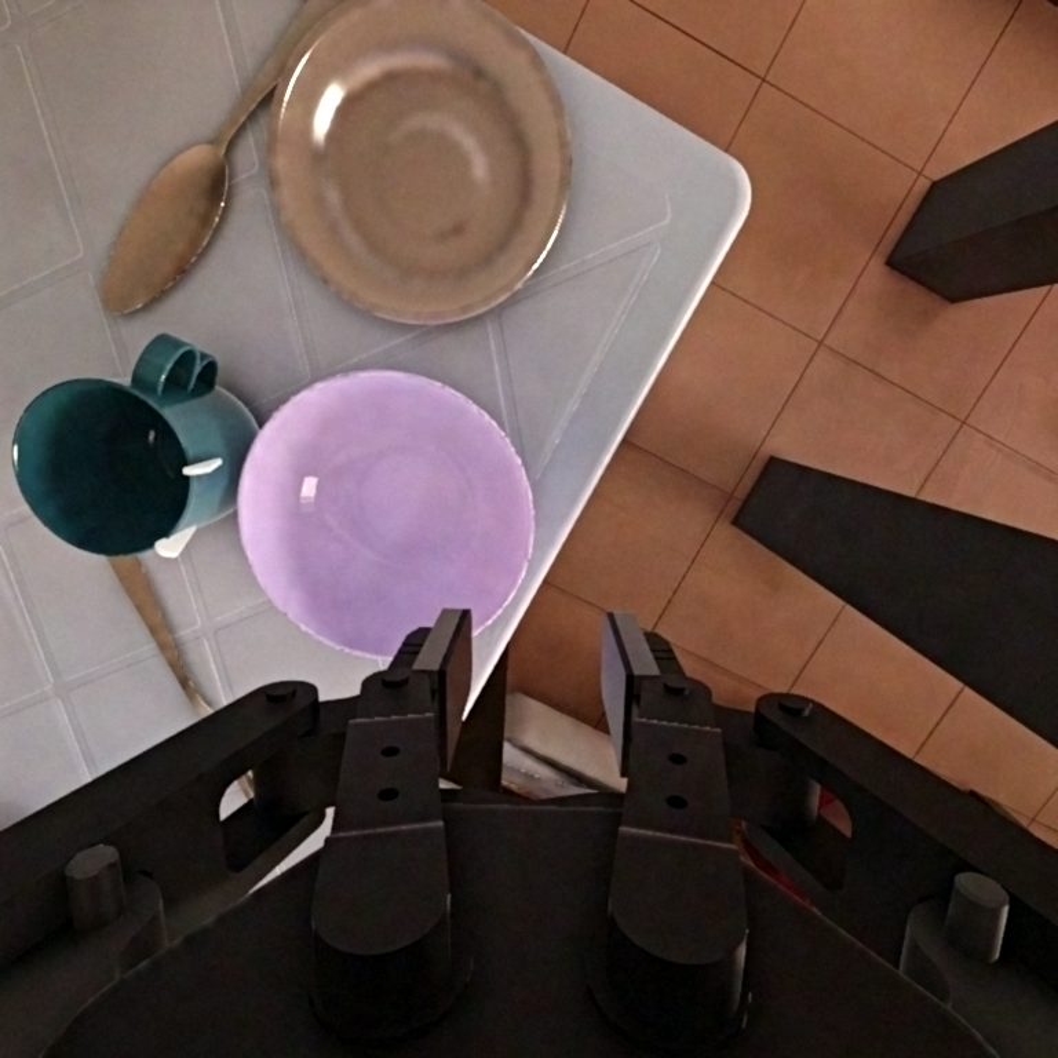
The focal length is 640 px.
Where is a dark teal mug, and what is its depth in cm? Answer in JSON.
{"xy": [106, 470], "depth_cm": 34.9}
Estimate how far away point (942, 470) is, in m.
1.155
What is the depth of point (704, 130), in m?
1.033
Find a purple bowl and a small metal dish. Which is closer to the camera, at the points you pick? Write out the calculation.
Purple bowl: pixel (321, 500), depth ~ 37.8 cm
Small metal dish: pixel (402, 145), depth ~ 34.2 cm
Depths: 34.2 < 37.8
Closer to the camera: small metal dish
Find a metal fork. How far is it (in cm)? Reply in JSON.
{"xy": [142, 594], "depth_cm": 40.3}
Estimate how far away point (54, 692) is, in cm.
42.6
